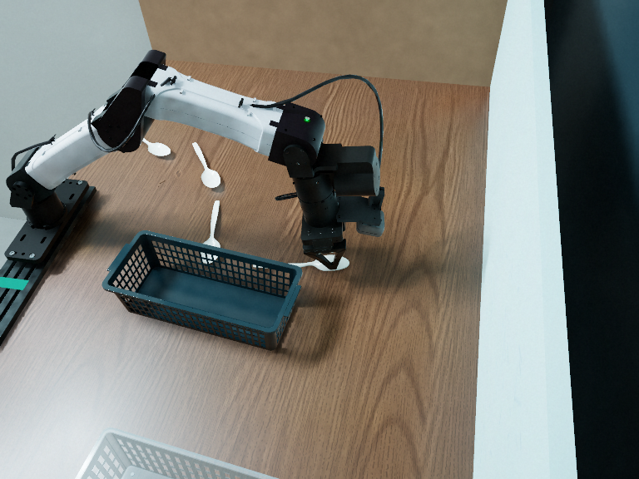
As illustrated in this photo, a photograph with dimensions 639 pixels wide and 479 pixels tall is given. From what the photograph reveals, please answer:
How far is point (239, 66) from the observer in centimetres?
147.0

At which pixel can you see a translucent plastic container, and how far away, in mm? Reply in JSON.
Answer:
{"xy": [109, 434], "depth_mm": 753}

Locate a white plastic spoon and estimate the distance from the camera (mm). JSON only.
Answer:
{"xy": [213, 180], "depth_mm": 1190}

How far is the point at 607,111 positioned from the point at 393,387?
548mm

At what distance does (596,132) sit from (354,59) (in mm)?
605

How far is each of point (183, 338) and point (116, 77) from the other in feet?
3.091

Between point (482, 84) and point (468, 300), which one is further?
point (482, 84)

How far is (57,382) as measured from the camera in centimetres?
90.2

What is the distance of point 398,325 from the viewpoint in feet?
3.101

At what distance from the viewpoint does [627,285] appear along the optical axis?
2.581 feet

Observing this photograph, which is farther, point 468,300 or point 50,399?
point 468,300

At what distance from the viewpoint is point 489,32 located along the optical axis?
4.167ft

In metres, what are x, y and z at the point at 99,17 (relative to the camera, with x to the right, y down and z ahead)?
(-0.544, -0.549, 1.467)

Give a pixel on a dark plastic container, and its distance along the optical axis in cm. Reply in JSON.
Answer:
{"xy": [232, 303], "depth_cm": 98.6}

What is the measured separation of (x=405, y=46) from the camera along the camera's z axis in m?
1.336

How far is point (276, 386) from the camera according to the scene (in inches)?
34.76

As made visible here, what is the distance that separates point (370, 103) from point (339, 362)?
668 mm

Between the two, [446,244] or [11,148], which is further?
[11,148]

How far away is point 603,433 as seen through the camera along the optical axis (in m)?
0.822

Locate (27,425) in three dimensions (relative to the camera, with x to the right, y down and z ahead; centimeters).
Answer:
(-42.2, 26.9, 85.8)
